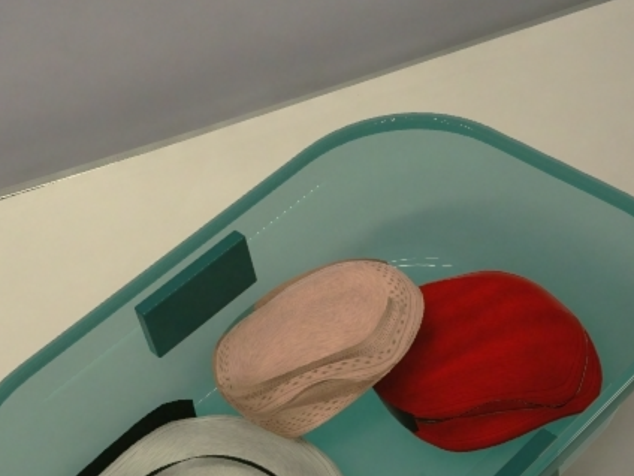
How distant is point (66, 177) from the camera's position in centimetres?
93.0

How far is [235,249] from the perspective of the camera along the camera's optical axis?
0.704 m

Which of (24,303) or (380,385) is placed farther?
(24,303)

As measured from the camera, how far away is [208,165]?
0.877 meters

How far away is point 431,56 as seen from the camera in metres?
0.965

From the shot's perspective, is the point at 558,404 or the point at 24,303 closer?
the point at 558,404

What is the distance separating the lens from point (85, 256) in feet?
2.720

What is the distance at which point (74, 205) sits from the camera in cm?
86.8

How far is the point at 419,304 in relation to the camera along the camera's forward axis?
67.3 cm

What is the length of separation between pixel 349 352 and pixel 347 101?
0.991 feet

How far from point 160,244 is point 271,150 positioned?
0.360 ft

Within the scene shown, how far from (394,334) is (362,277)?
0.044 metres

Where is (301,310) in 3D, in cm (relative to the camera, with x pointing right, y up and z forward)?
(-0.9, -3.9, 68.0)

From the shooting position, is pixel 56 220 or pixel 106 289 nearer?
pixel 106 289

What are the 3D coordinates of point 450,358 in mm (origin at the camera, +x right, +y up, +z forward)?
(71, -64, 665)

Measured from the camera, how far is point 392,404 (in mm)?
661

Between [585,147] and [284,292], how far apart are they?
9.60 inches
